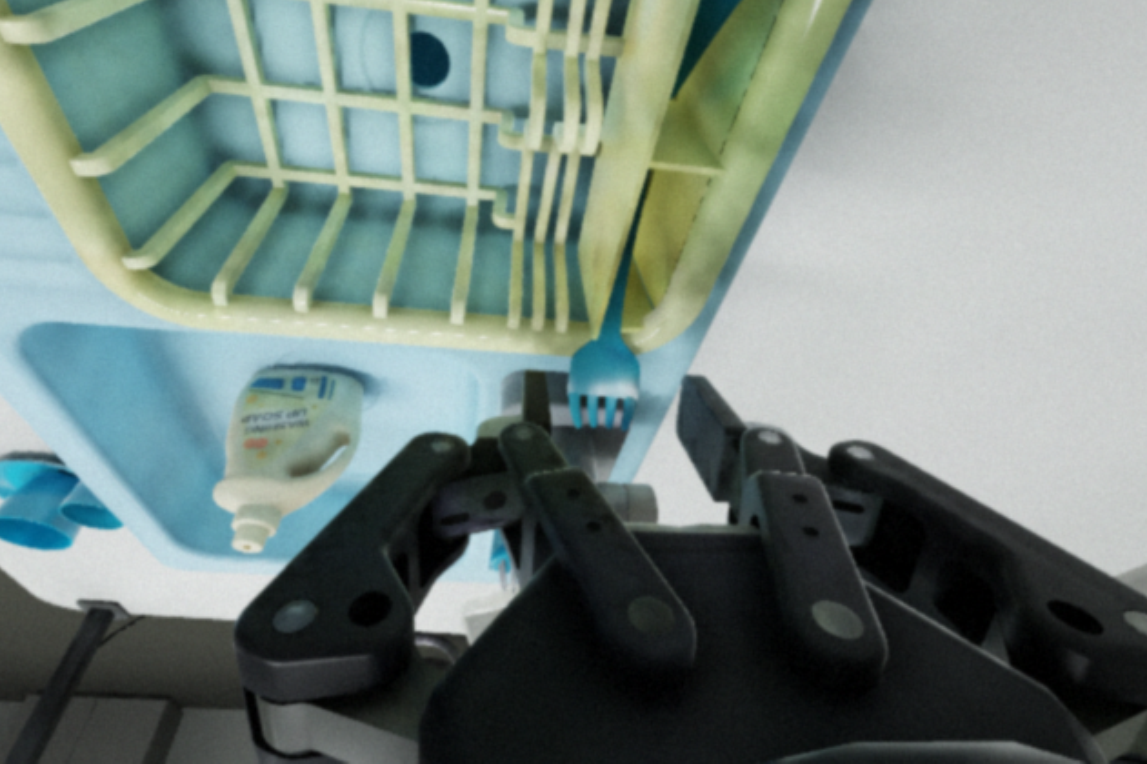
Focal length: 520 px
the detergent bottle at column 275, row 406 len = 8.4 cm
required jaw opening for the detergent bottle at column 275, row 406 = 5.4 cm
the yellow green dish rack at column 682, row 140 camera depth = 14.3 cm
